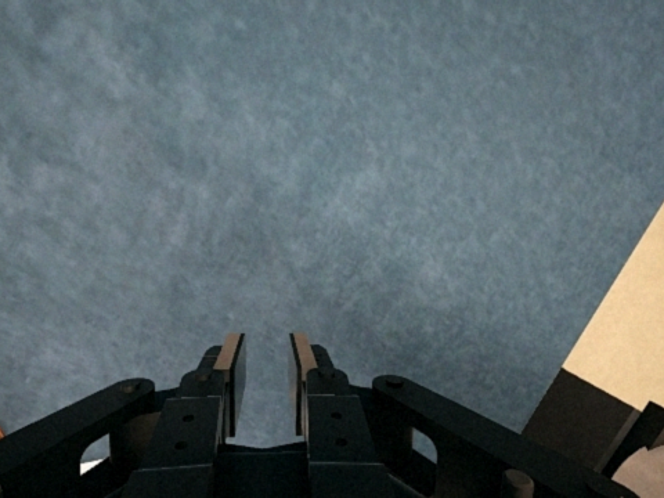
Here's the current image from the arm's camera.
Operator: Point x=410, y=295 is less than 20 inches from camera, true? Yes or no?
Robot: Yes.
Operator: Seen from the camera, which is farther off, point x=111, y=422 or point x=170, y=25?
Robot: It would be point x=170, y=25.
Operator: Depth to point x=238, y=111, please.
Robot: Approximately 13.9 inches.
Operator: Depth reading at point x=569, y=246?
Robot: 16.6 inches.
Operator: Range to point x=440, y=154?
Robot: 15.3 inches from the camera.
Operator: Distance of point x=487, y=291 from the lens?
Robot: It's 16.2 inches away.
